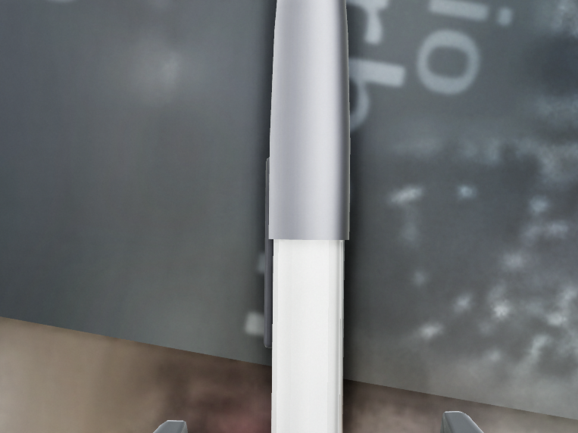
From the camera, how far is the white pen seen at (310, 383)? Around 10.9 centimetres.
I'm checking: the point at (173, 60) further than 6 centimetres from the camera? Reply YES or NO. YES
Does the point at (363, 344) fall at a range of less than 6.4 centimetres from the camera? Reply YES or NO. NO
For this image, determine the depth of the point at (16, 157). Around 12.3 centimetres.
